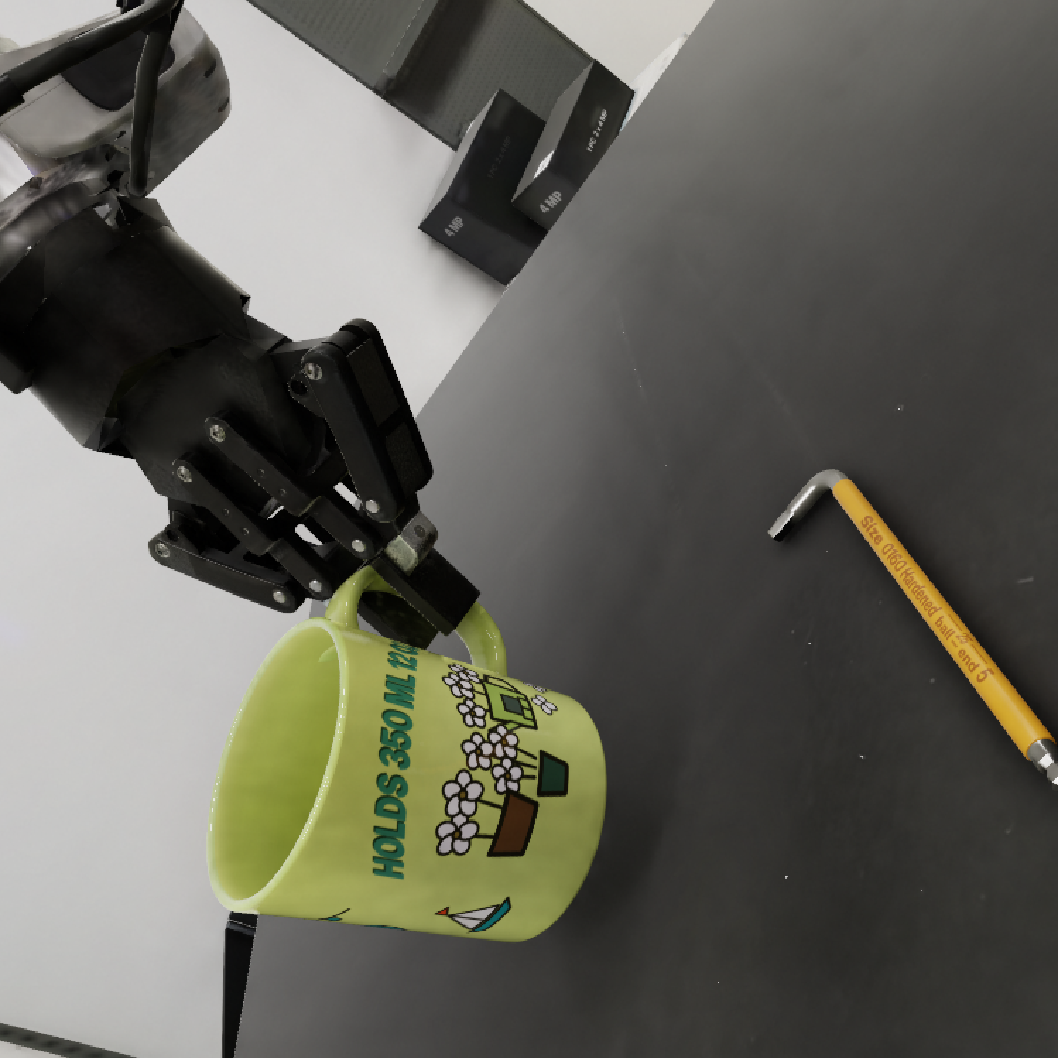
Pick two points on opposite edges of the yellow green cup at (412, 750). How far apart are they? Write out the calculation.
True size: about 12.4 cm
Edges: (228, 730), (605, 772)
Size in the image = sqrt((605 - 228)^2 + (772 - 730)^2) = 379 px
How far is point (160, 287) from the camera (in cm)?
31.8
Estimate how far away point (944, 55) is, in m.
0.454
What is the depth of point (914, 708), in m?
0.282
